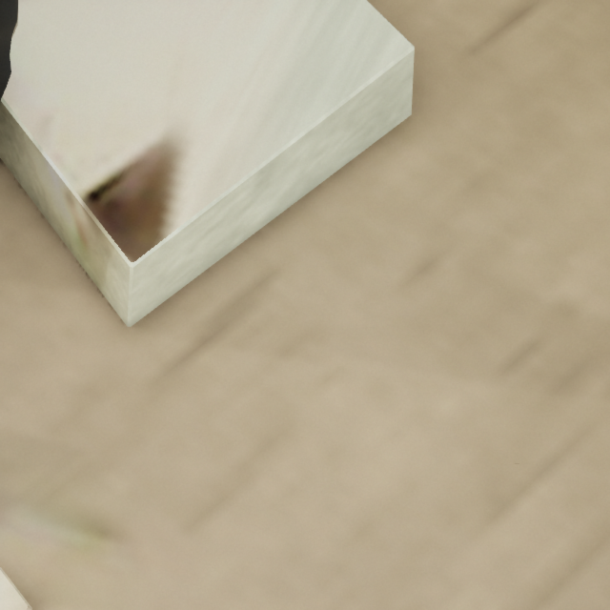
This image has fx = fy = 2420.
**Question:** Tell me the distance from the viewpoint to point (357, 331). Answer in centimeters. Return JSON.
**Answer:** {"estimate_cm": 60}

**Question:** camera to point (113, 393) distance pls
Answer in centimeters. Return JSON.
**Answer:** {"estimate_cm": 58}

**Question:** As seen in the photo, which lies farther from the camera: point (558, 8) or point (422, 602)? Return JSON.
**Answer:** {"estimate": "point (558, 8)"}

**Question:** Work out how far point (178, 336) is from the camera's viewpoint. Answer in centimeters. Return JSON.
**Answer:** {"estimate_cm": 59}

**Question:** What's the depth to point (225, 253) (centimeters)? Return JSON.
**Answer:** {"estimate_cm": 61}

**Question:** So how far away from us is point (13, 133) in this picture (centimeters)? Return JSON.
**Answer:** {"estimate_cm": 61}

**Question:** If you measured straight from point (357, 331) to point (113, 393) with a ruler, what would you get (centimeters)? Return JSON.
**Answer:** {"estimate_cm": 6}

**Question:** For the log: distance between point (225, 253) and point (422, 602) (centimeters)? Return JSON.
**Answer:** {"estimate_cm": 11}

